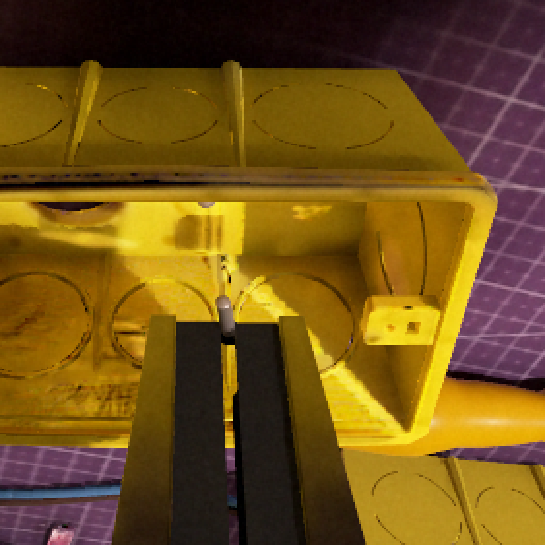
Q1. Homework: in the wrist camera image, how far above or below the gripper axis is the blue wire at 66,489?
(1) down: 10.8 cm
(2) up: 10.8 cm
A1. (1)

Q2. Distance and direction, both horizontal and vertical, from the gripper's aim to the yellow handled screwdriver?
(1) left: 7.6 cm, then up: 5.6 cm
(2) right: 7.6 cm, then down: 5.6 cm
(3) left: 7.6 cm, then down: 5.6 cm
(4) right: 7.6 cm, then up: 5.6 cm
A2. (2)

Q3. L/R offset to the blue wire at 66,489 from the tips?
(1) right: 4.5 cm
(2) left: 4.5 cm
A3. (2)

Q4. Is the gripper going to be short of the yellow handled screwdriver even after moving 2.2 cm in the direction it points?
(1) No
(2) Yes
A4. (2)

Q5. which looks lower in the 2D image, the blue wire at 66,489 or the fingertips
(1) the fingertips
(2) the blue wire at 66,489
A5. (2)

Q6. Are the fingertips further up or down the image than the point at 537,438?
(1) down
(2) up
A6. (2)

